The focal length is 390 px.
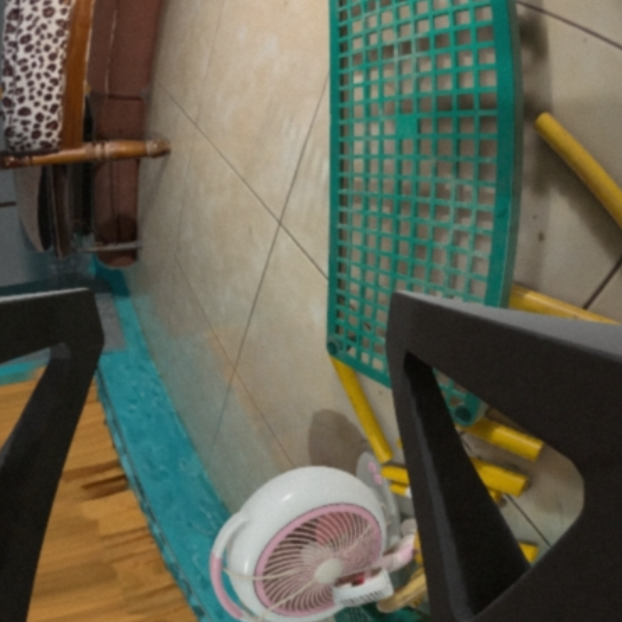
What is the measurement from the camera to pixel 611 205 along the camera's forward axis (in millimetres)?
223

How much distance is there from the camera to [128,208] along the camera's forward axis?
1.273m

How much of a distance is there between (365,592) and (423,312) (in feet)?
1.635

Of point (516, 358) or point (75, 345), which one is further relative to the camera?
point (75, 345)

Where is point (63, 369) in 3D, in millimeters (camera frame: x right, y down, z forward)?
(-49, 13, 66)

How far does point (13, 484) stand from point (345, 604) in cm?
51.6

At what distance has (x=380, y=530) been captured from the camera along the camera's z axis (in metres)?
0.498

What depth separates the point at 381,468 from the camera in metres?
0.527

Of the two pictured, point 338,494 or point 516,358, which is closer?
point 516,358

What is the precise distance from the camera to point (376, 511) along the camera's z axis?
19.52 inches

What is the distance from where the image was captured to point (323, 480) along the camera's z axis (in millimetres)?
471

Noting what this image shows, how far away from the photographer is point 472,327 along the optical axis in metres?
0.043

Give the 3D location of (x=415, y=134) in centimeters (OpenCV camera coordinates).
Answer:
(9.9, -16.2, 32.3)

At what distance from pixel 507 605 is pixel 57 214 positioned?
1.374 metres

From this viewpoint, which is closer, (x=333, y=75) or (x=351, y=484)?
(x=333, y=75)

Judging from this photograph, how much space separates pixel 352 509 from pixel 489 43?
1.779 feet

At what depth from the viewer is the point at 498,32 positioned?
0.225 m
